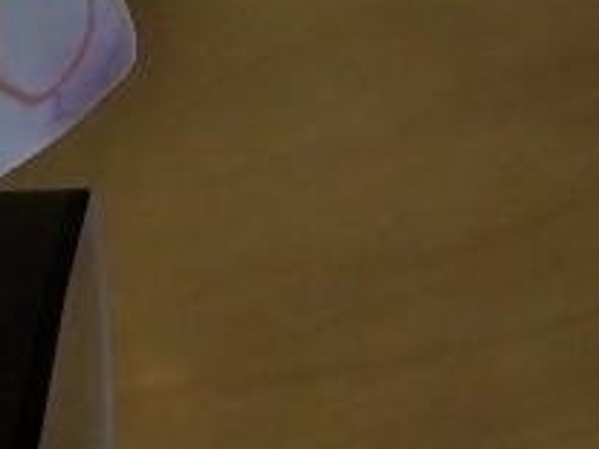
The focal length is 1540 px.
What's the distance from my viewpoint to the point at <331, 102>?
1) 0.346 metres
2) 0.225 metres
2)
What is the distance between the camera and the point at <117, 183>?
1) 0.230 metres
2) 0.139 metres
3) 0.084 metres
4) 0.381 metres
1)
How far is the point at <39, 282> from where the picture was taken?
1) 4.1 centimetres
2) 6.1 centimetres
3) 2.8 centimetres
2)
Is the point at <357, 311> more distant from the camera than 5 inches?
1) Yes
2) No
1)
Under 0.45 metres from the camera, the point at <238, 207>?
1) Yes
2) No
1)
